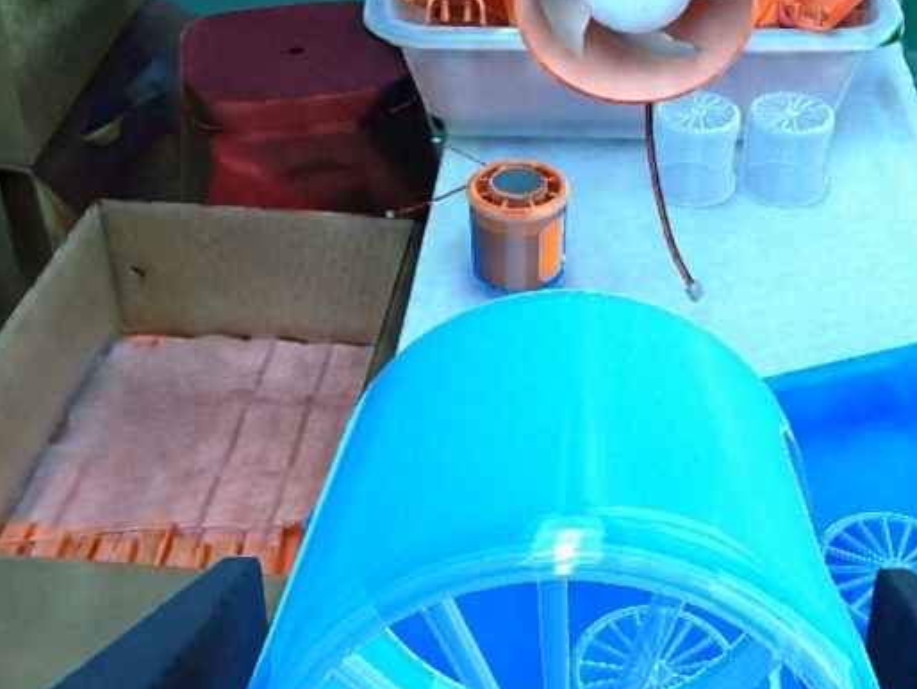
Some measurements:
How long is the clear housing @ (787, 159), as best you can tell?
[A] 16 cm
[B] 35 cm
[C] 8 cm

[C] 8 cm

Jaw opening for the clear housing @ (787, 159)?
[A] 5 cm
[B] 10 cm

[A] 5 cm

